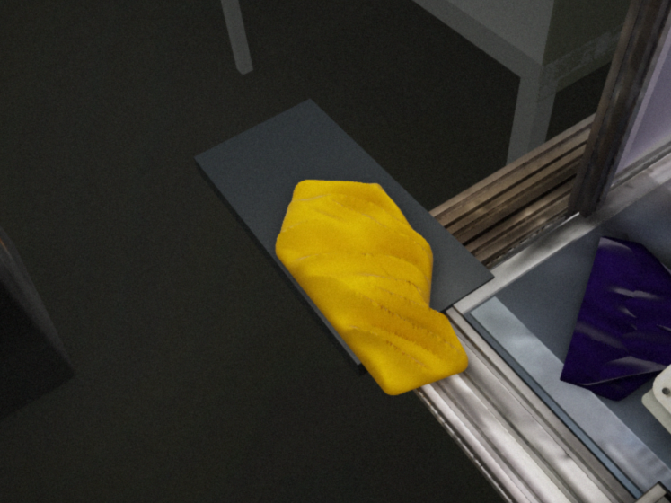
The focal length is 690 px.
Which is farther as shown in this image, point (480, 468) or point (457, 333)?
point (457, 333)

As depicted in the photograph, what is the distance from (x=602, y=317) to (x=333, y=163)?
383 mm

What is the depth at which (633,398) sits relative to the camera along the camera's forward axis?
688 mm

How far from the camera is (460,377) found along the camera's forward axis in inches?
28.28

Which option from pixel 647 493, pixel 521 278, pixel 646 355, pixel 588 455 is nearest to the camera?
pixel 647 493

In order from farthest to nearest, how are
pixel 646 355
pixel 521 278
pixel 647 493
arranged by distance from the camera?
1. pixel 521 278
2. pixel 646 355
3. pixel 647 493

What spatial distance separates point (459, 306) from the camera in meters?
0.766

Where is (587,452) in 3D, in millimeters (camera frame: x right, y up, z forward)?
(241, -193, 662)

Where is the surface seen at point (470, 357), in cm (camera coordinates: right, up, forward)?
(14.3, -11.2, 73.2)

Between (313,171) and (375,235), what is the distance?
0.171 meters

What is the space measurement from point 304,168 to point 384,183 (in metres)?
0.110

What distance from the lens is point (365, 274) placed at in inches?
28.95

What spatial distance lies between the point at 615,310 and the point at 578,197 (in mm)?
156

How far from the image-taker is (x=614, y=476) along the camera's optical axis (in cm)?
66.2

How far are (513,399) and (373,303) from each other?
0.172 metres

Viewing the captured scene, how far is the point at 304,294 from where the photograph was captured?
31.00 inches

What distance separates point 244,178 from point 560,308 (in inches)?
16.74

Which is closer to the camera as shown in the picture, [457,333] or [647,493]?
[647,493]

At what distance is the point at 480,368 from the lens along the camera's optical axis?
2.371 ft

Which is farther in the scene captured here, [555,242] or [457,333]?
[555,242]

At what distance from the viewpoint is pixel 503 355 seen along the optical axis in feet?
2.385

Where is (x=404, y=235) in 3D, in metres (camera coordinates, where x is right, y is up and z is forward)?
(0.076, 0.017, 0.760)

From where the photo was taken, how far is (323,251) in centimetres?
78.7
